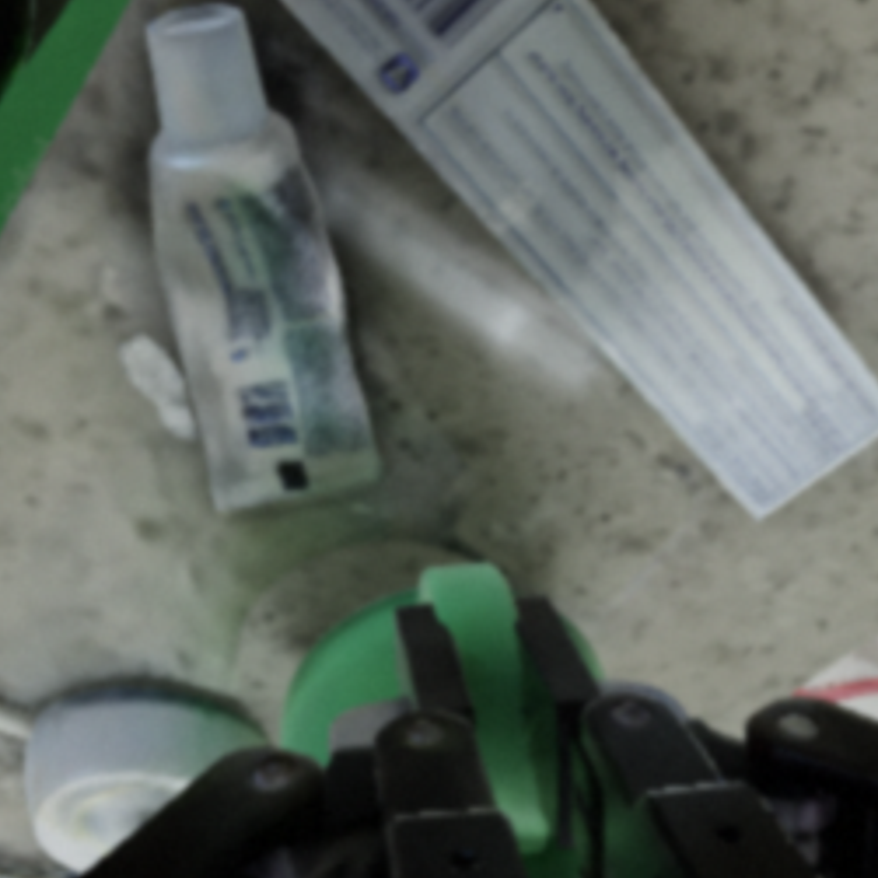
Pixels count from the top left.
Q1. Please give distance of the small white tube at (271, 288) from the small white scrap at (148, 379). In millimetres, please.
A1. 37

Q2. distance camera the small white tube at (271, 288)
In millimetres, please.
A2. 202

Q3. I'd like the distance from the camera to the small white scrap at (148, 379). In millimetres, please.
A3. 222

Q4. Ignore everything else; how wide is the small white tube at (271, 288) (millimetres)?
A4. 33

